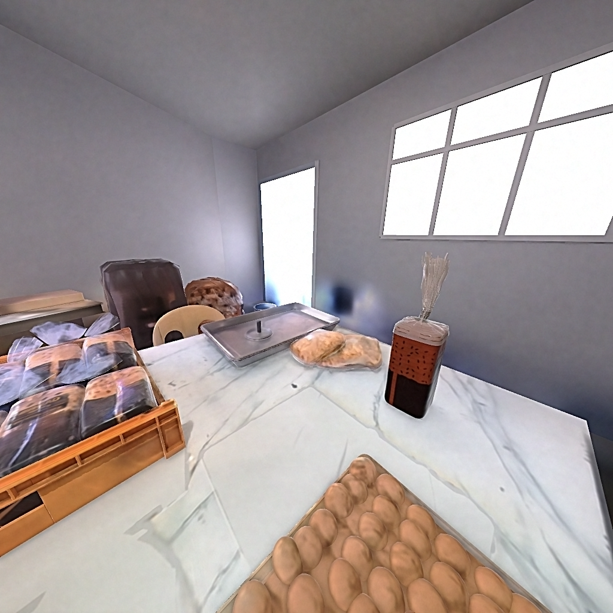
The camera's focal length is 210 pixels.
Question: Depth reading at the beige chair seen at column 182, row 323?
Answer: about 1101 mm

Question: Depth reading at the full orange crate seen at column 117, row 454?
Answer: about 385 mm

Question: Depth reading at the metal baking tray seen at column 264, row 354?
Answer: about 799 mm

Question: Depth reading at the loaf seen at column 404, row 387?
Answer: about 552 mm

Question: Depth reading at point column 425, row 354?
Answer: about 498 mm

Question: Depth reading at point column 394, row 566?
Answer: about 295 mm

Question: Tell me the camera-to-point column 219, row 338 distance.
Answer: about 922 mm

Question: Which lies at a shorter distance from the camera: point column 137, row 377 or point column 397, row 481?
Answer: point column 397, row 481

